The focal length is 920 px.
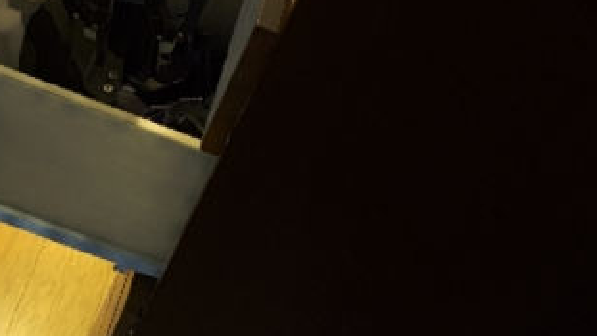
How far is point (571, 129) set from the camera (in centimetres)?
59.8

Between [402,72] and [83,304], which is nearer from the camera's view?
[402,72]

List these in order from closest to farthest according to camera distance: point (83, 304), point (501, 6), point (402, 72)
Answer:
point (501, 6), point (402, 72), point (83, 304)

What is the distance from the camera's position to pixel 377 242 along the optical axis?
69.8 cm

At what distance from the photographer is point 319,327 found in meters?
0.785

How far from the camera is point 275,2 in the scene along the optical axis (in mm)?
605

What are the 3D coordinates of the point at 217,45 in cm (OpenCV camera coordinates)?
(-8.3, -12.6, 94.6)

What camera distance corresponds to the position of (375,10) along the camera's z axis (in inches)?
21.81

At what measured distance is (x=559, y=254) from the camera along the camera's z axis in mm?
680

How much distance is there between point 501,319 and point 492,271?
2.35 inches

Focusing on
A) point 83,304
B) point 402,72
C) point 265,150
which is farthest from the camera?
point 83,304

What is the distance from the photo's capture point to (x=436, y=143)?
0.621 metres

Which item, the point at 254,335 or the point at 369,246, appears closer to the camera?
the point at 369,246

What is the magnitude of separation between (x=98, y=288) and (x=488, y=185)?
1189 mm

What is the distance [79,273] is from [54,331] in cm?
13.8

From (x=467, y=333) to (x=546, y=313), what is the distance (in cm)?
6.5

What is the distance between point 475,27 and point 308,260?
0.247 m

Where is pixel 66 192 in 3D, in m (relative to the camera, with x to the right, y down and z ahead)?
(-0.195, 0.020, 0.756)

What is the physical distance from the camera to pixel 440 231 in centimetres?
68.0

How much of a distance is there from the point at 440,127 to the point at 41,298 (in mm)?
1198

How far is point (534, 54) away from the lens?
562 mm

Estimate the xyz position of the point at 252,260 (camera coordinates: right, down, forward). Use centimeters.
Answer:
(-3.7, 7.4, 73.4)
